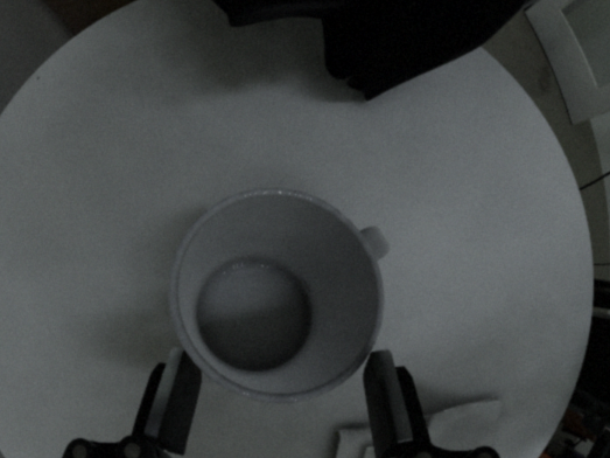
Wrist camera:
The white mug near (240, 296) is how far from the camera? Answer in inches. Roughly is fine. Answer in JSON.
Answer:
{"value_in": 7}
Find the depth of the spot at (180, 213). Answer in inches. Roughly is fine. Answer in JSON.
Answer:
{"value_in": 8}
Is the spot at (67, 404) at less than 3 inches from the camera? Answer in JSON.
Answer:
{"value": false}
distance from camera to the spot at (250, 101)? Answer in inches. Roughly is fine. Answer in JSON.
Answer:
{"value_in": 8}
